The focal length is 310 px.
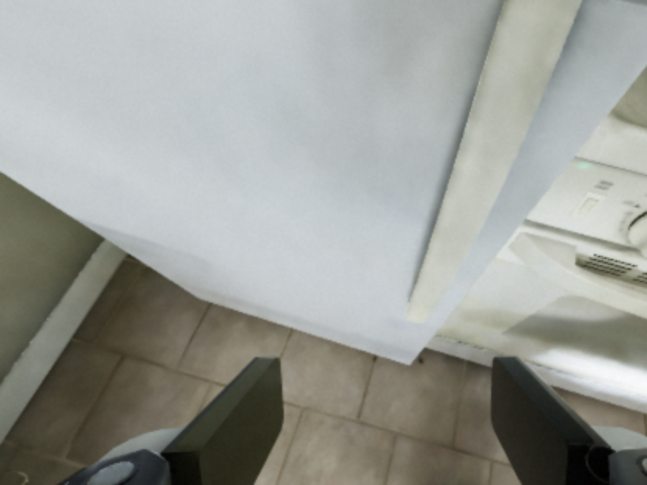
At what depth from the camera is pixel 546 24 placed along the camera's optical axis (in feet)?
0.366

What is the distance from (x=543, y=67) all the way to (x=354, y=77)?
0.319ft

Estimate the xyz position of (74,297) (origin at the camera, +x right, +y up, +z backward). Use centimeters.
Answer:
(-76.6, -19.9, -121.4)

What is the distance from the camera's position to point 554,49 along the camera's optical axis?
113 millimetres

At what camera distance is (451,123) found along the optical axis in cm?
17.5

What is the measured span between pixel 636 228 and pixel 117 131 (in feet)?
1.630

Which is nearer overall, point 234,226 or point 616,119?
point 616,119

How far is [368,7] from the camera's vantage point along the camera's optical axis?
0.495 feet

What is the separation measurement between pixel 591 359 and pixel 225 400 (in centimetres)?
79.0

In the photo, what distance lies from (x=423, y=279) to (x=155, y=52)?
240 millimetres

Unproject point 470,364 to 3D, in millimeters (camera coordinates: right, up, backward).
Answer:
(516, -423, -932)

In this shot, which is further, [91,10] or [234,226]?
[234,226]

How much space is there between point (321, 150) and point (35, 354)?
1292 millimetres

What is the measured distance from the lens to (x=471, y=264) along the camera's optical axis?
0.285 meters

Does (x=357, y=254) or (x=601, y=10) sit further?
(x=357, y=254)

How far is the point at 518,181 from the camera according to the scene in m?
0.183

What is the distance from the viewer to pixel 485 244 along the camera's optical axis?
250 millimetres

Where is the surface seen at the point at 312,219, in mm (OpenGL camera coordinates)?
(-2, 21, -340)

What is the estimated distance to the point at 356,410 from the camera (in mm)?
933

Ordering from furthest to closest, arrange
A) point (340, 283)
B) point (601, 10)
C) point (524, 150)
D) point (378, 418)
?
point (378, 418), point (340, 283), point (524, 150), point (601, 10)

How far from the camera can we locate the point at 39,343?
3.753ft

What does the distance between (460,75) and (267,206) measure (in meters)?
0.243

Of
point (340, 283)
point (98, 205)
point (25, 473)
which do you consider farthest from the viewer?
point (25, 473)
